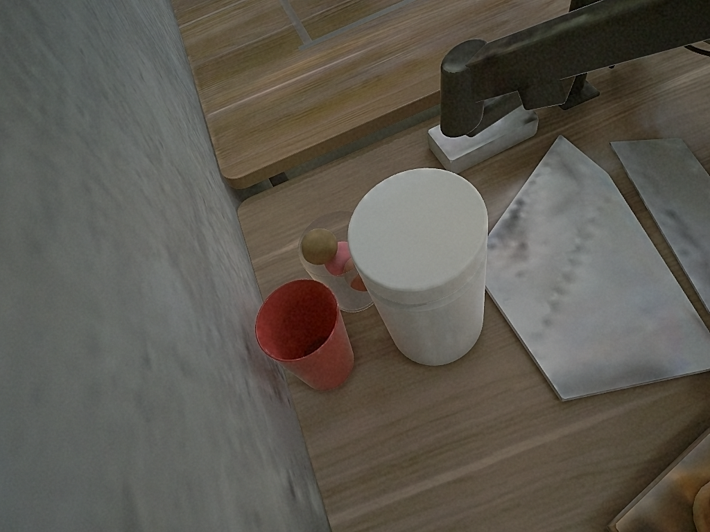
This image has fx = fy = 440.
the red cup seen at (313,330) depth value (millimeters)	510
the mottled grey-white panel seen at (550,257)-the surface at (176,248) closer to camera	surface at (176,248)
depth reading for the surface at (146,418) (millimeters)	223
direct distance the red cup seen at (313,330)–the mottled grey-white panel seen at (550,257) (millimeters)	288
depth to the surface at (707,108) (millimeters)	594
